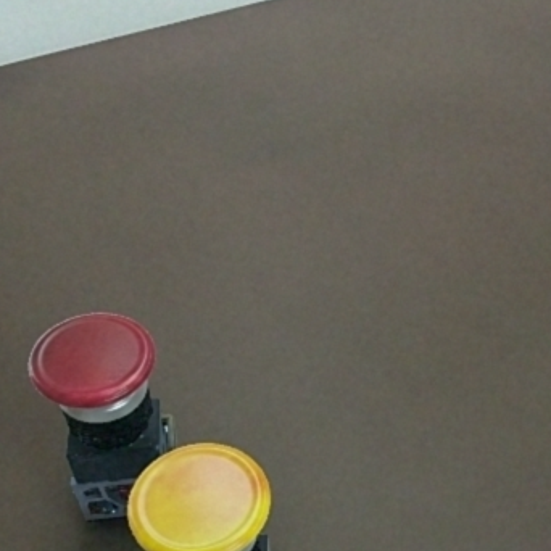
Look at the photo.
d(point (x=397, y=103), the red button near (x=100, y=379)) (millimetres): 343
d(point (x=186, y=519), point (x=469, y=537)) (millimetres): 125
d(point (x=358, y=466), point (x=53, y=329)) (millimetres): 127
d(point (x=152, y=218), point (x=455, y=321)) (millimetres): 177
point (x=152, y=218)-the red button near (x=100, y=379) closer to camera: red button near (x=100, y=379)
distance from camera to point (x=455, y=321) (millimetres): 370
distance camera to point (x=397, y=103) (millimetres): 531
